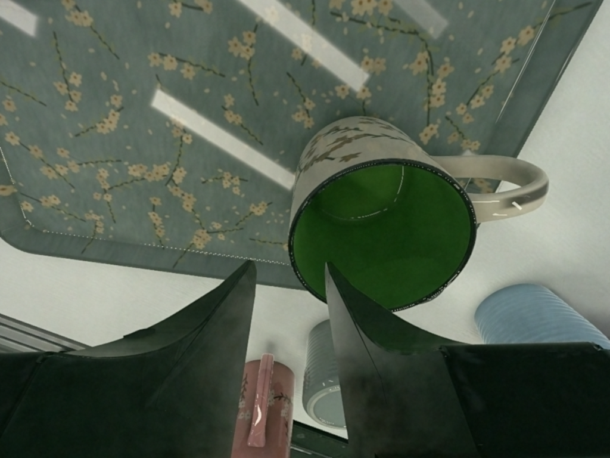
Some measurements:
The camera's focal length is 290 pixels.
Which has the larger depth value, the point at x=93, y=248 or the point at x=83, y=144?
I'd go with the point at x=93, y=248.
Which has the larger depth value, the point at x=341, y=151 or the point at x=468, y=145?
I'd go with the point at x=468, y=145.
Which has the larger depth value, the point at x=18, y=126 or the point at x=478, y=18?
I'd go with the point at x=18, y=126.
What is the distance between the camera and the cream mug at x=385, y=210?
That's 26.6 cm.
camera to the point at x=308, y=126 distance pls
23.8 cm from the camera.
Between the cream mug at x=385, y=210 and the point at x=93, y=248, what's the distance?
29.1 cm or so.
